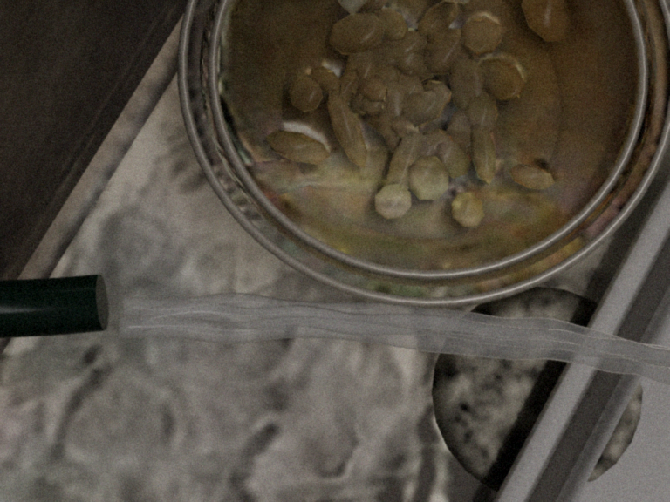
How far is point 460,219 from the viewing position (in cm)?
72.6

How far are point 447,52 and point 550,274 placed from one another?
4.72 inches

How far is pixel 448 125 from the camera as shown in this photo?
74.1cm

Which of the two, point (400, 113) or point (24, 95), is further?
point (400, 113)

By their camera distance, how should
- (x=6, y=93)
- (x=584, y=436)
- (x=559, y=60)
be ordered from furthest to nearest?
(x=559, y=60) → (x=584, y=436) → (x=6, y=93)

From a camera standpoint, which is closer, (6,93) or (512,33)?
(6,93)

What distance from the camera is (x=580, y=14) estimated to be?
0.747 metres

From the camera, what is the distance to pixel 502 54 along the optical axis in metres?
0.760

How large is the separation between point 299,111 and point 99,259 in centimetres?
10.8

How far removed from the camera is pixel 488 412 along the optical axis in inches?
28.57

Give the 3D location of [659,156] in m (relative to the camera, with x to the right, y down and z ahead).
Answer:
(0.131, -0.038, 0.694)

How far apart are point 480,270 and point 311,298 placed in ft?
0.284

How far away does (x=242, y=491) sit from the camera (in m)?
0.719

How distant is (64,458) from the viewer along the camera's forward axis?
28.47 inches

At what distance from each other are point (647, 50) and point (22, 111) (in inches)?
10.17

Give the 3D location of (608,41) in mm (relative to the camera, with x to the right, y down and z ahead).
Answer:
(117, -90, 738)

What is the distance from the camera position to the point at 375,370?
73.1cm
